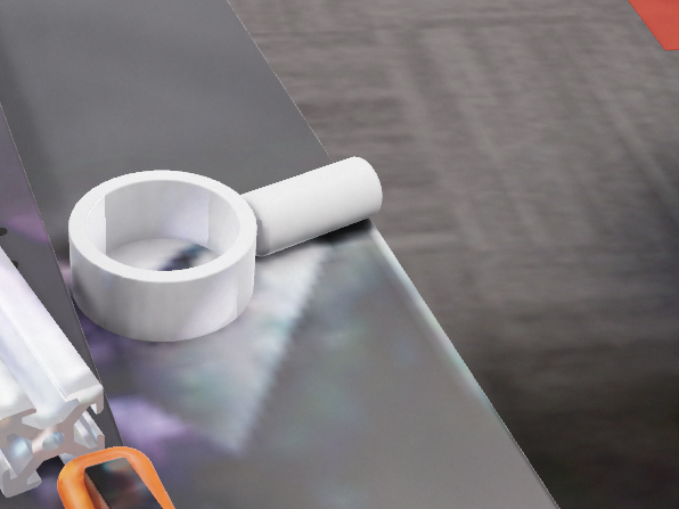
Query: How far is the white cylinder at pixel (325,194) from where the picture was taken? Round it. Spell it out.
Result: sixty-nine centimetres
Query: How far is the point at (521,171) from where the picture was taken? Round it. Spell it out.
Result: two hundred nine centimetres
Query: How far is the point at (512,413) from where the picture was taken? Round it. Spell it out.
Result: one hundred sixty-seven centimetres
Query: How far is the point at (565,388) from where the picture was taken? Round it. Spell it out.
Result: one hundred seventy-two centimetres
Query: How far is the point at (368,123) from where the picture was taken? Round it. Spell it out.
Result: two hundred sixteen centimetres
